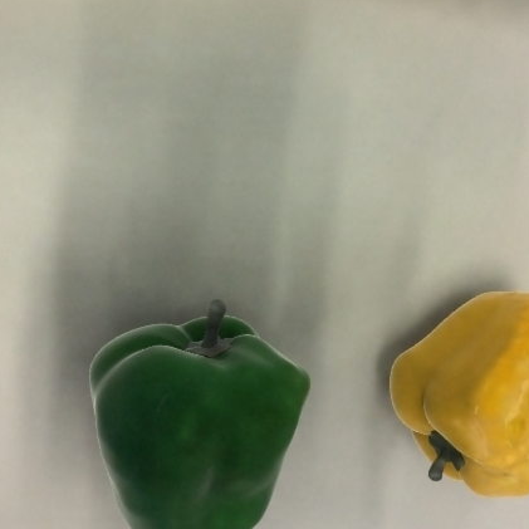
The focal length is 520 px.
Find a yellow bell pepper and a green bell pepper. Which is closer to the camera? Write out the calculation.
Yellow bell pepper: at (507, 381), depth ≈ 20.3 cm
Green bell pepper: at (169, 405), depth ≈ 16.3 cm
Depths: 16.3 < 20.3
Closer to the camera: green bell pepper
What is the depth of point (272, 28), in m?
0.249
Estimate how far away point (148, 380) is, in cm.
16.7
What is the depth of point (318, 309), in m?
0.259
